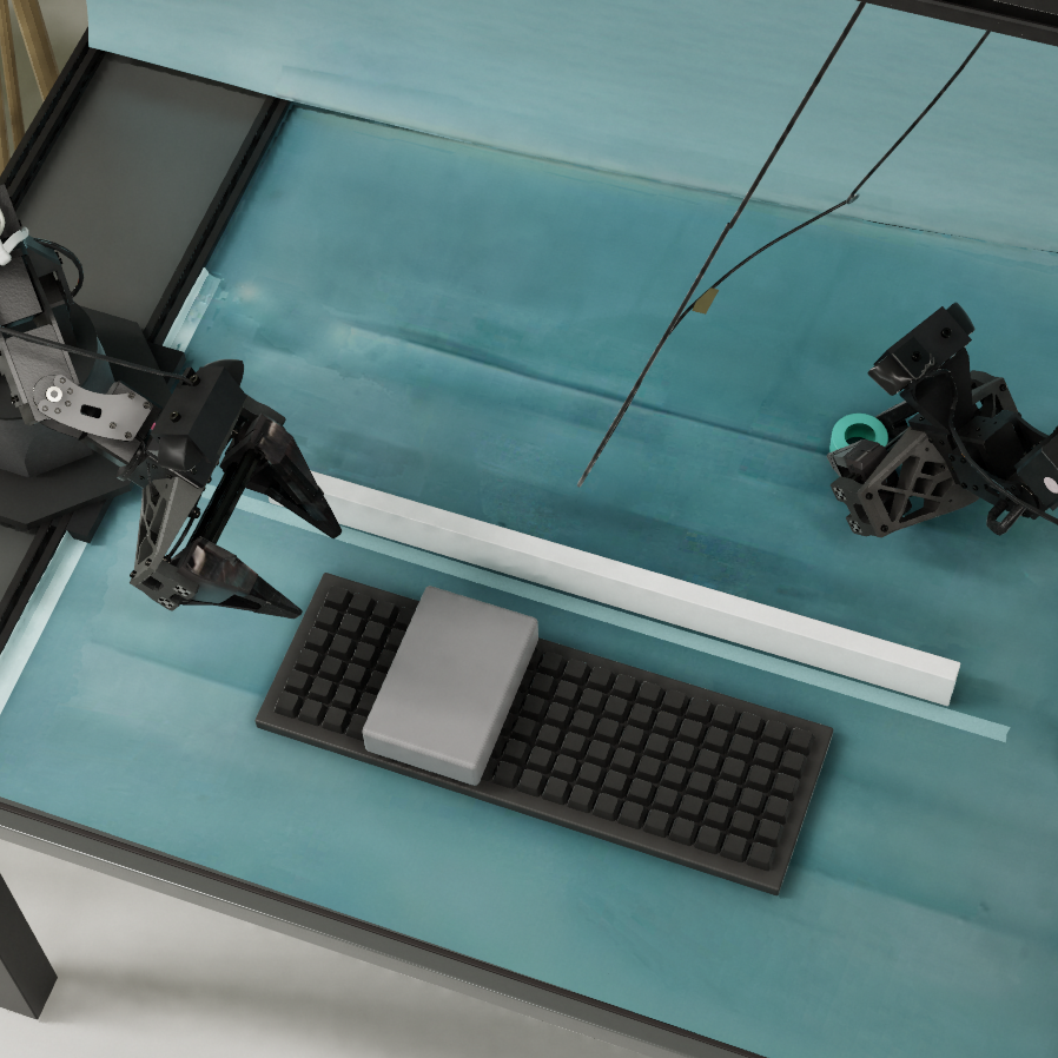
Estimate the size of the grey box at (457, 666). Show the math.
Physical size ~ 13.3 cm
Opposite edges: (416, 766), (484, 602)
Size in pixels = sqrt((484 - 416)**2 + (766 - 602)**2) = 178 px
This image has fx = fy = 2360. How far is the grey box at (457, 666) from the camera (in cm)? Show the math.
Distance from the camera = focal length * physical size / size in pixels = 2360 * 13.3 / 178 = 176.3 cm
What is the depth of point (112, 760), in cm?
173.4
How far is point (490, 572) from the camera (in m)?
1.798
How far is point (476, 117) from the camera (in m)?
1.987
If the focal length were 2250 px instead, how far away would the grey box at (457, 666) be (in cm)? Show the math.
Distance from the camera = focal length * physical size / size in pixels = 2250 * 13.3 / 178 = 168.1 cm
